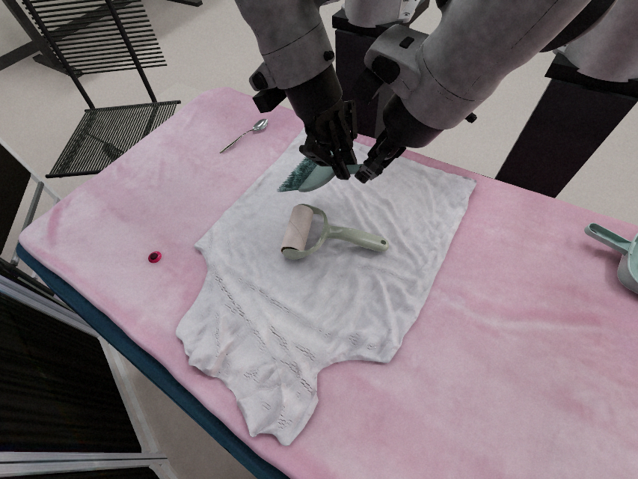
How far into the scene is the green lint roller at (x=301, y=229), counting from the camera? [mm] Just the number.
606
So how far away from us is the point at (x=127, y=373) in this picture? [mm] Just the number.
1145
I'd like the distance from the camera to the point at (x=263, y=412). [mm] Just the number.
469
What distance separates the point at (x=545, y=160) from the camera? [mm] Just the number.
747
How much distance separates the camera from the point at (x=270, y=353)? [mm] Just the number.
522
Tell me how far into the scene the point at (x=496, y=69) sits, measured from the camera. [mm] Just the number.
284
